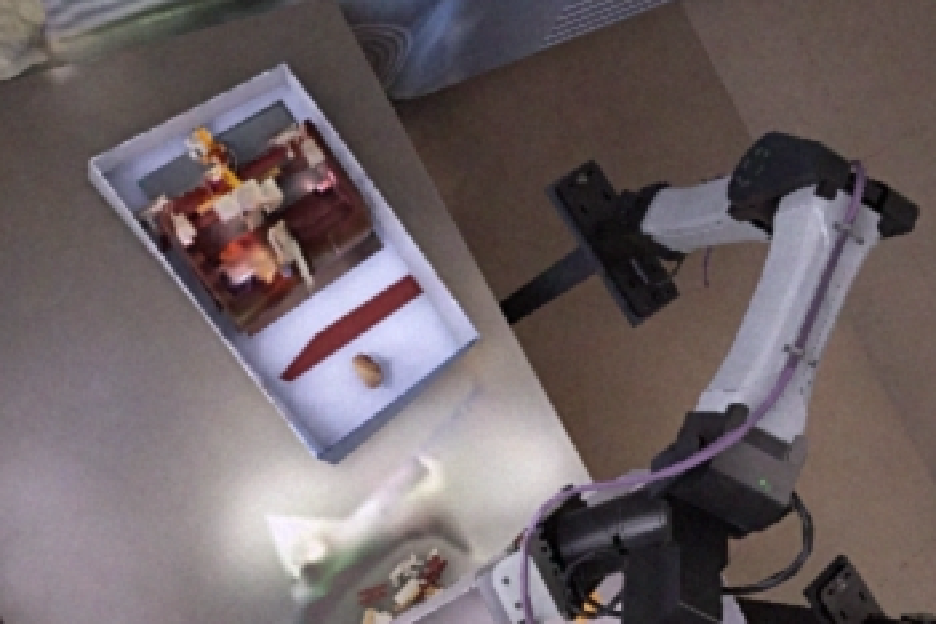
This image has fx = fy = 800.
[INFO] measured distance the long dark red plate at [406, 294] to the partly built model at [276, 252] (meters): 0.155
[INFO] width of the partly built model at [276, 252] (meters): 0.200
